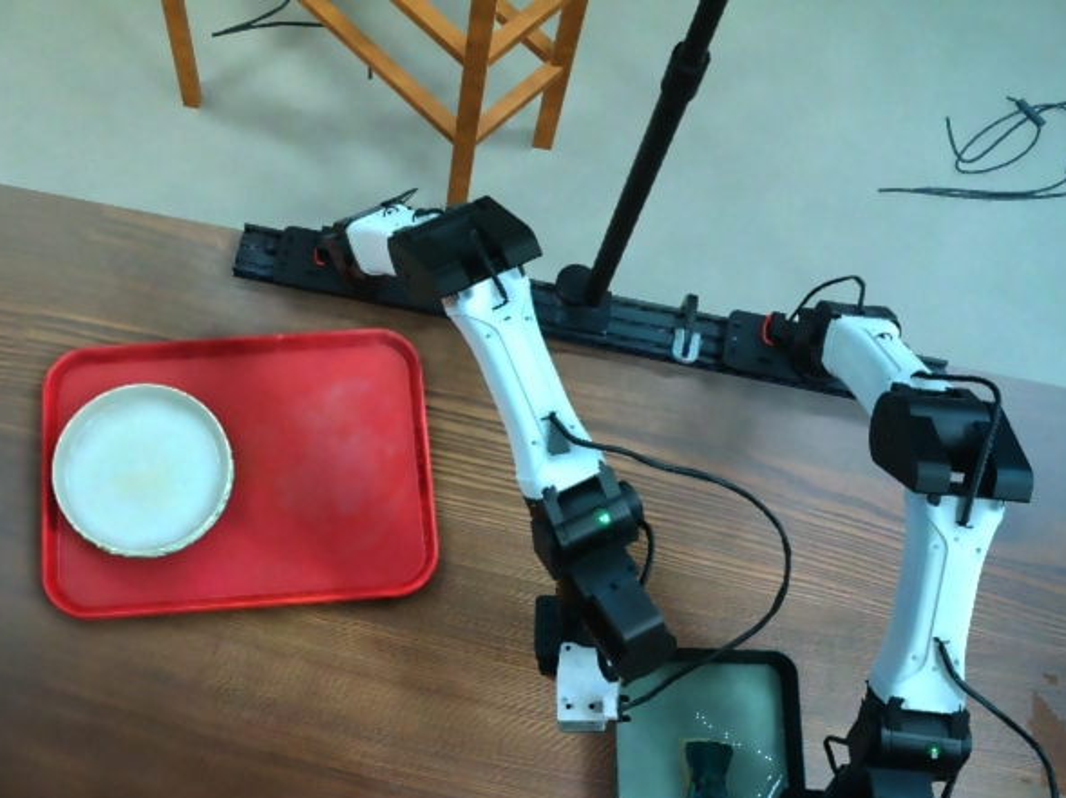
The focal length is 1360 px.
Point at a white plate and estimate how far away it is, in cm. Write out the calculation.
Position in the image: (125, 437)
Edge pixels: (61, 509), (222, 428)
Size in the image = √((222 - 61)² + (509 - 428)²) = 180 px
Physical size ≈ 18.5 cm
Depth = focal length · physical size / size in the image = 1360 · 18.5 / 180 = 139.8 cm
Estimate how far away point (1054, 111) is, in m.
2.507
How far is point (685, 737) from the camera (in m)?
1.363
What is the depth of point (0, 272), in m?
1.534
